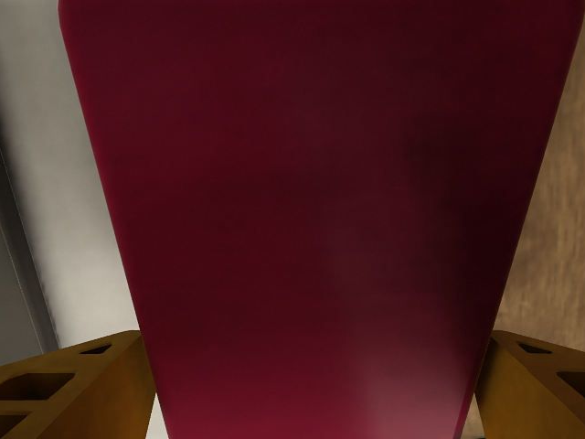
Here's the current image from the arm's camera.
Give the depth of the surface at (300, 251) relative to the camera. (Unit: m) I'd estimate 0.070m.
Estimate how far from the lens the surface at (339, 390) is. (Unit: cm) Around 8.7cm.
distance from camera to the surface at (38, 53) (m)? The camera is 0.094m from the surface at (38, 53).
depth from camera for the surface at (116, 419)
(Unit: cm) Around 7.6cm.
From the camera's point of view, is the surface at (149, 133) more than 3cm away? Yes.
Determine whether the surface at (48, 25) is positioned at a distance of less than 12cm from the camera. Yes.
